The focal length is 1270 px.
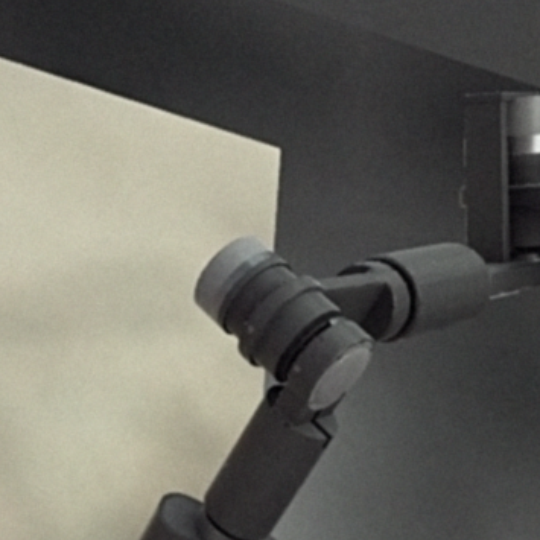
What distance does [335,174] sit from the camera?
240.2 cm

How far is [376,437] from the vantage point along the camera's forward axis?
6.900 ft

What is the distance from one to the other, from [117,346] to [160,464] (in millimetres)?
113

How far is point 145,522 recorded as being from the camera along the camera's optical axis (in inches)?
39.44

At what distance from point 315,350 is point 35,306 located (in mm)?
420

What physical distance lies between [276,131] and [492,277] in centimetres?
151.4

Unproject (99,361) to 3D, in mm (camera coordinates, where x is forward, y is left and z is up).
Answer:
(1068, 144, -77)

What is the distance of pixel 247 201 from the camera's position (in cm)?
123.1

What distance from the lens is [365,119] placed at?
8.255 feet

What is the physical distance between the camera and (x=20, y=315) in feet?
3.486

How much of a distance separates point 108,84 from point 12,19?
0.708ft

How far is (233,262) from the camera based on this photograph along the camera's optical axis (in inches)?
29.59

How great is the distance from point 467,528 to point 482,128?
1236 millimetres

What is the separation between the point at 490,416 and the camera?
87.41 inches

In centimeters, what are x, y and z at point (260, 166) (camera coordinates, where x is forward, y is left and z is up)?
(126.3, 0.9, 10.2)

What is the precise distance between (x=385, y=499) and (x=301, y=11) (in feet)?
3.525

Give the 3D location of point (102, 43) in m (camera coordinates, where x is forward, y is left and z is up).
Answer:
(2.363, 0.313, 0.424)

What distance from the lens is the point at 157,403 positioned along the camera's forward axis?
3.499ft
